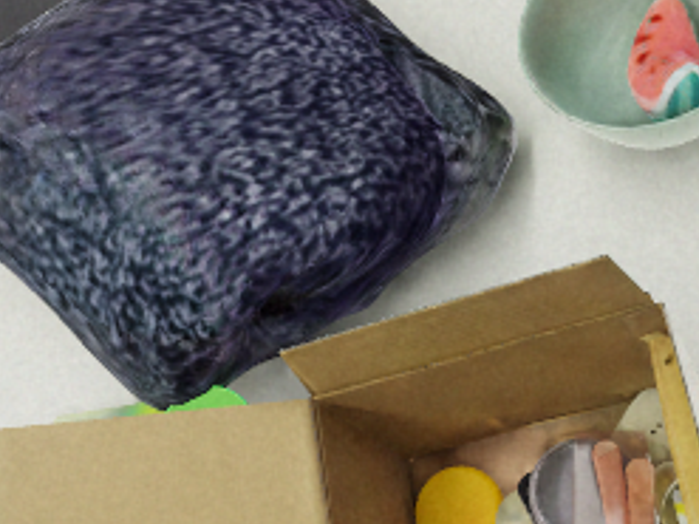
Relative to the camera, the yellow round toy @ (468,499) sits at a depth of 82 cm.
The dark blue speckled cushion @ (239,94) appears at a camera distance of 85 cm.
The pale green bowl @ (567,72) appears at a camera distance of 93 cm.
